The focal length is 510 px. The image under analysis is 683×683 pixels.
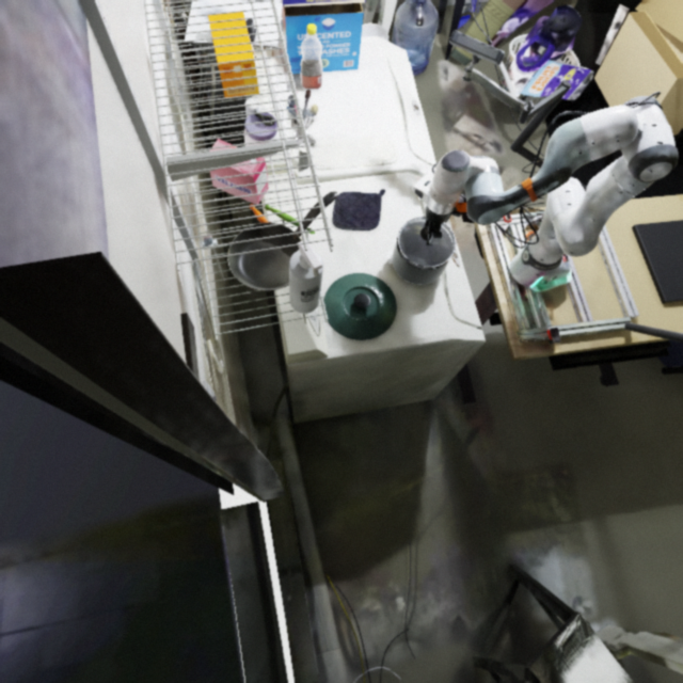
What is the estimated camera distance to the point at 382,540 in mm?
2290

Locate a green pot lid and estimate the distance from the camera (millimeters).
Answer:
(360, 316), 1675 millimeters

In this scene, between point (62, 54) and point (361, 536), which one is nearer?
point (62, 54)

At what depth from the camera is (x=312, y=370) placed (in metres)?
1.711

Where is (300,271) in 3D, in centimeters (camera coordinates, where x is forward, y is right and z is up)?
(115.8, -9.3, 15.9)

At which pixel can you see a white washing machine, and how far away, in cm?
(423, 139), 203.3 cm

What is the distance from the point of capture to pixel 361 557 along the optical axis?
2.260m

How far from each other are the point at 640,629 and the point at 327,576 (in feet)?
4.537

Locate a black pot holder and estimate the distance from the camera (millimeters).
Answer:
[355,210], 1825 millimeters

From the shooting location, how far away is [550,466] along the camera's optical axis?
2.448 meters

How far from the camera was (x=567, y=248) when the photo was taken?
150.9cm

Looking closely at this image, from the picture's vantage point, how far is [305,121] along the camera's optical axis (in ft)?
6.441

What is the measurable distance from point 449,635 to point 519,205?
1817 millimetres

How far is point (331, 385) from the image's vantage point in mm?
1932

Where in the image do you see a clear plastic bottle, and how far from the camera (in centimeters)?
(312,42), 184.3 centimeters

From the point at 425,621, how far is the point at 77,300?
228.0cm

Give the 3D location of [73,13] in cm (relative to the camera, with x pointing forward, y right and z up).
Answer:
(67.4, -35.4, 43.3)

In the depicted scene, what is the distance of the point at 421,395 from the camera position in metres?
2.386

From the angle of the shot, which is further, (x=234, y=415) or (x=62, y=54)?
(x=234, y=415)

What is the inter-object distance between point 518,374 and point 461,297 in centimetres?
100.3
